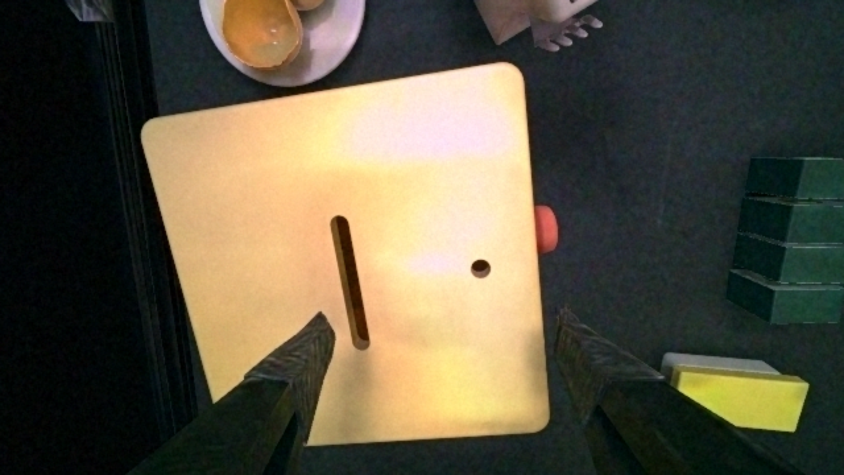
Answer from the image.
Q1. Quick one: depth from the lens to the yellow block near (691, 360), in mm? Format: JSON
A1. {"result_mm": 254}

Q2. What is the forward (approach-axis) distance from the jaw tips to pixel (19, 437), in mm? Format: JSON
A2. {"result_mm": 12}

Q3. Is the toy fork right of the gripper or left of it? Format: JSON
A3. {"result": "right"}

